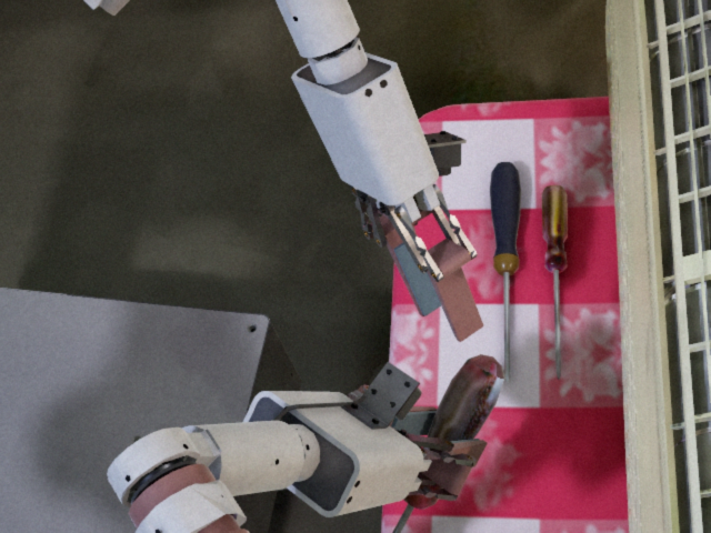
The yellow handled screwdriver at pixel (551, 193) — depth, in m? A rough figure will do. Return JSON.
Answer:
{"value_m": 1.13}
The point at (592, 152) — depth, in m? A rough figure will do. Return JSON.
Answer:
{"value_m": 1.17}
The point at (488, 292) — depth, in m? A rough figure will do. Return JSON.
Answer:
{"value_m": 1.12}
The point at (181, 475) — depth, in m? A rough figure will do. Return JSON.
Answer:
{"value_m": 0.61}
